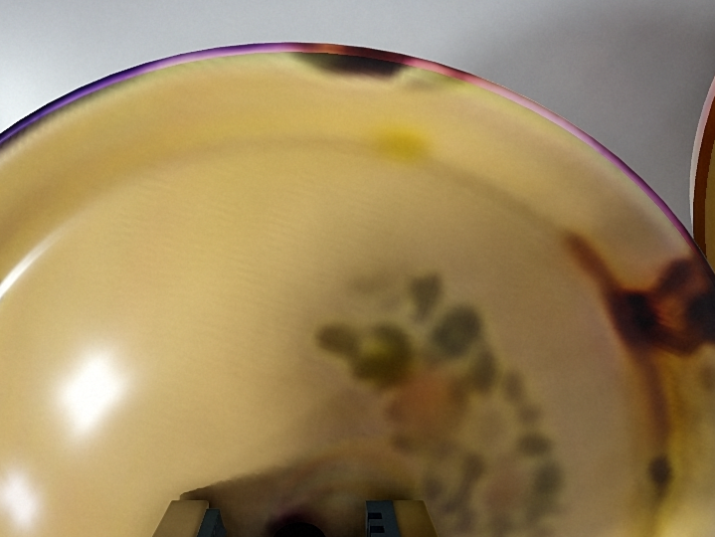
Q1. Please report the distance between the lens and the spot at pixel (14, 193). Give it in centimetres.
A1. Approx. 9.7 cm.

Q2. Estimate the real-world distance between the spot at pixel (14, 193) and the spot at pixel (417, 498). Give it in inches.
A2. Approx. 3.0 in.

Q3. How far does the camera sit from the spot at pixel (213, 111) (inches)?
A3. Approx. 3.8 in.

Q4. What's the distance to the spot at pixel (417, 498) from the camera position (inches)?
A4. Approx. 4.2 in.

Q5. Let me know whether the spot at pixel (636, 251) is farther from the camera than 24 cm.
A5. No.

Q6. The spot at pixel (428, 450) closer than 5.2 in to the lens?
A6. Yes.

